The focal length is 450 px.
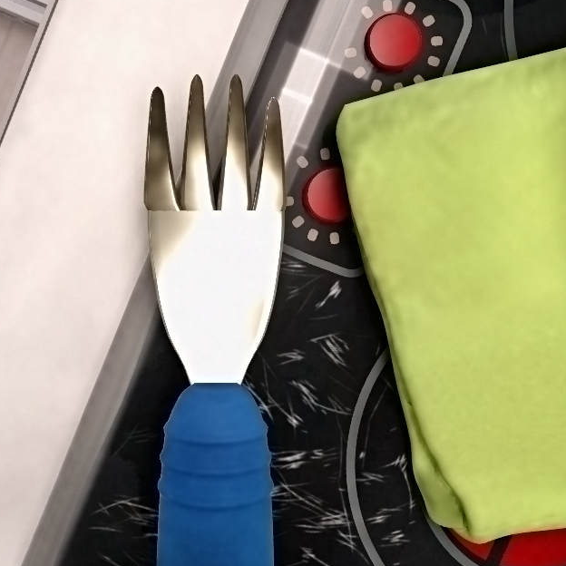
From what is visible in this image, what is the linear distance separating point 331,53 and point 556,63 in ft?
0.149

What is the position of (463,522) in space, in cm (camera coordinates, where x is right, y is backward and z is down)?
(3.9, -11.3, 5.2)

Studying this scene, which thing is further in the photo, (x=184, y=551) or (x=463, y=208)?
(x=463, y=208)

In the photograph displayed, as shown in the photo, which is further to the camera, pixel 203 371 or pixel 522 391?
pixel 522 391

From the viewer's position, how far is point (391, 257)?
97mm

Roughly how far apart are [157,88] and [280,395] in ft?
0.233

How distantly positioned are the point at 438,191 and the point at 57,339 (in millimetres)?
90

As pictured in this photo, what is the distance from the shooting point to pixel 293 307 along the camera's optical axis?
105 millimetres

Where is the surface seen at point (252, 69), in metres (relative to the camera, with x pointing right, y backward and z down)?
(-0.007, -0.096, -0.048)

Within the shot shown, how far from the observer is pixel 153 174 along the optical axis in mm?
78

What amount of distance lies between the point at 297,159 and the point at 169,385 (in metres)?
0.059

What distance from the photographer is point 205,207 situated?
0.080 meters

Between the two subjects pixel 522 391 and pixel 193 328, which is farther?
pixel 522 391

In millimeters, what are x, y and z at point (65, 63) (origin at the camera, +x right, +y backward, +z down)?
(-50, -93, -50)

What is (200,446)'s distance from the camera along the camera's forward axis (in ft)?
0.250

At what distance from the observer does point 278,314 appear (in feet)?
0.343

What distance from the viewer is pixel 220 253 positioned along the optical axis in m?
0.081

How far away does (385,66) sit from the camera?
9.9cm

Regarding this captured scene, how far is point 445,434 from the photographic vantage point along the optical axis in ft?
0.345

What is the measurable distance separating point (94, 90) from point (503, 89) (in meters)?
0.088

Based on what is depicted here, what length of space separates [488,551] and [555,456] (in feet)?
0.098
